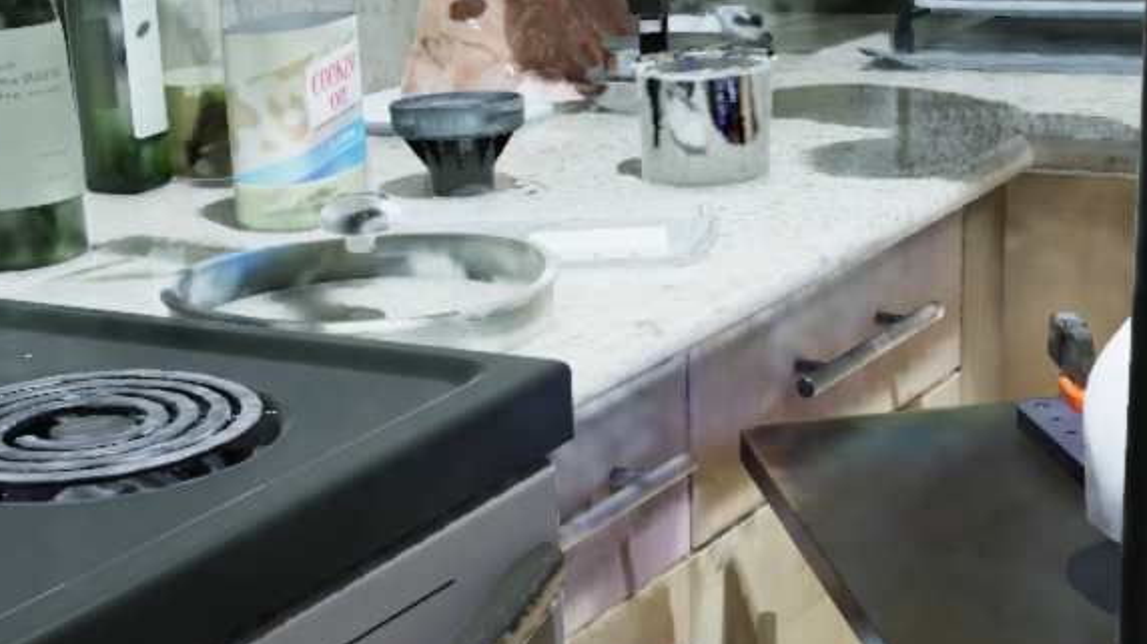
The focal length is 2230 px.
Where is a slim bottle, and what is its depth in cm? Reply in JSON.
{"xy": [123, 87], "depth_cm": 160.9}
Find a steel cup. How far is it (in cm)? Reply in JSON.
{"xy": [732, 91], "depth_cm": 150.6}
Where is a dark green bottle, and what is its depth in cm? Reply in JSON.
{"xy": [11, 35], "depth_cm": 137.6}
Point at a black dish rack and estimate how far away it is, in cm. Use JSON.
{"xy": [907, 13], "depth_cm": 199.1}
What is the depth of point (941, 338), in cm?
160.7
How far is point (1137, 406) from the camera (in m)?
0.743
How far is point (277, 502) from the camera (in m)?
0.810
